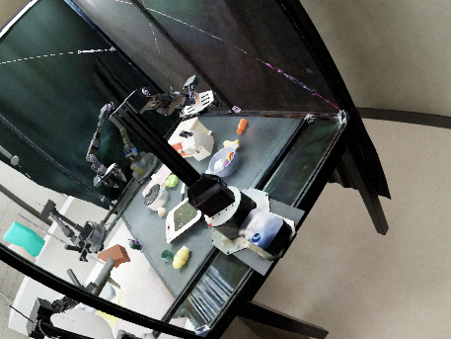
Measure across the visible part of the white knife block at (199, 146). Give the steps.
Real size ~ 13.5 cm
Edge pixels: (181, 142), (211, 149)
Apparent size = sqrt((211 - 181)**2 + (149 - 142)**2) = 31 px
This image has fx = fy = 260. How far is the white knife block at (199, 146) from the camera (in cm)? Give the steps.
Depth = focal length * real size / apparent size = 260 * 13.5 / 31 = 113.2 cm
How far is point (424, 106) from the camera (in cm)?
129.3
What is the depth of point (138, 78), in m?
1.422
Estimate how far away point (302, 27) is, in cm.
54.7
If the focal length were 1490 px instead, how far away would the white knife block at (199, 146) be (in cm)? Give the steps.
Depth = focal length * real size / apparent size = 1490 * 13.5 / 31 = 648.9 cm
